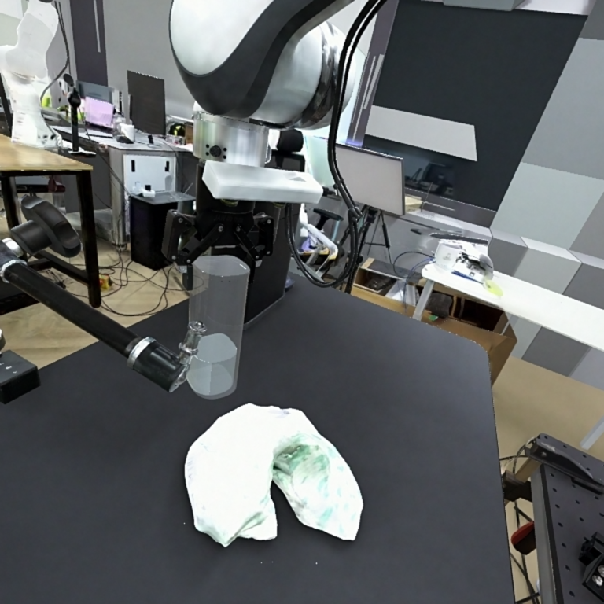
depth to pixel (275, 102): 27.1 centimeters.
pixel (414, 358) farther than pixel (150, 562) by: 42.4 centimeters.
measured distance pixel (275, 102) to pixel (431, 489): 51.1 centimeters.
